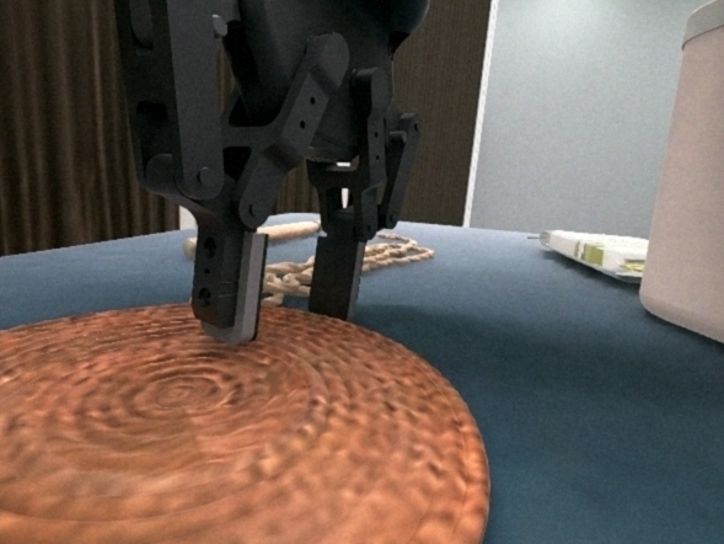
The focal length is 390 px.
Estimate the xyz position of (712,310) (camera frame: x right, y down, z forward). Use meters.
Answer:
(0.169, 0.019, 0.190)

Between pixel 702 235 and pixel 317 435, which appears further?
pixel 702 235

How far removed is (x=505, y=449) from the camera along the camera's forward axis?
0.330ft

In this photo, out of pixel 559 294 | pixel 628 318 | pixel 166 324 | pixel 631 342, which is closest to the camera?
pixel 166 324

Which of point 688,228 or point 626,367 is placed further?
point 688,228

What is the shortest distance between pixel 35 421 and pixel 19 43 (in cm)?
85.6

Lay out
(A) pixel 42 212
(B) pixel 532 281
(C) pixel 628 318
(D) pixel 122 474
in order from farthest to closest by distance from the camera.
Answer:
(A) pixel 42 212, (B) pixel 532 281, (C) pixel 628 318, (D) pixel 122 474

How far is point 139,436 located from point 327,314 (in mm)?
98

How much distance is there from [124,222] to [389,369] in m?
0.855

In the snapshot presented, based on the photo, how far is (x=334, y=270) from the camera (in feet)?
0.576

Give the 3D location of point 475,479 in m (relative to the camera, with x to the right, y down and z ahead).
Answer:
(0.024, 0.043, 0.083)

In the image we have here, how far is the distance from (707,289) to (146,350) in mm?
248

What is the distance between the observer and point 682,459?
0.336ft

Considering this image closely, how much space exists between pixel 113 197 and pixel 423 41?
3.478ft

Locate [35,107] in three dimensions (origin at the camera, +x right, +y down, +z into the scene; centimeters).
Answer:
(-57.2, -28.7, 67.6)

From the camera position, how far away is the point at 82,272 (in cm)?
23.1

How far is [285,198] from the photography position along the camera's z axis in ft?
3.626

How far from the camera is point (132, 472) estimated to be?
7.8cm

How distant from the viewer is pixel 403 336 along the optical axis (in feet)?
0.562

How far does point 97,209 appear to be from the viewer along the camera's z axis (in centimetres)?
77.2

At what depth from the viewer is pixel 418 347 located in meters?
0.160

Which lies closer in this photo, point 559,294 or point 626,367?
point 626,367

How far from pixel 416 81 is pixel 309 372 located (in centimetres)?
137.6
